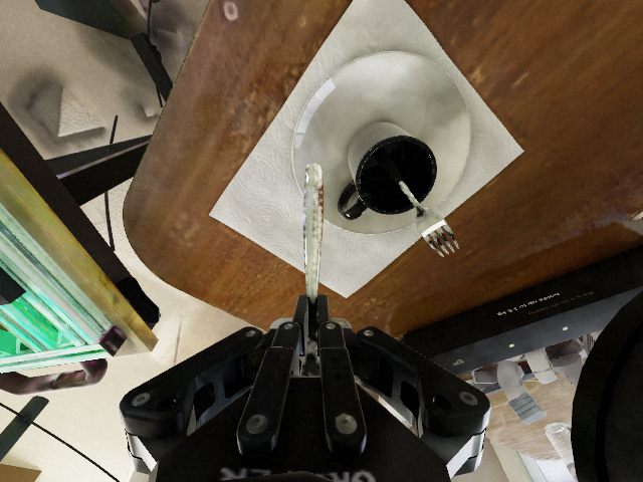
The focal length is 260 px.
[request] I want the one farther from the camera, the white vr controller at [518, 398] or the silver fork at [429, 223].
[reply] the white vr controller
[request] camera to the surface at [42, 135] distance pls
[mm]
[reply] 1071 millimeters
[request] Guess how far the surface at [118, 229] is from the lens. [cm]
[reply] 130.8 centimeters
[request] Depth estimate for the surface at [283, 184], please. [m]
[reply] 0.376 meters
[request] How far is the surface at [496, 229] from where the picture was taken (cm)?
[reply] 42.2 centimeters
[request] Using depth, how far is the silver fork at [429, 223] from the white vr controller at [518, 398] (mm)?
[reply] 500 millimeters
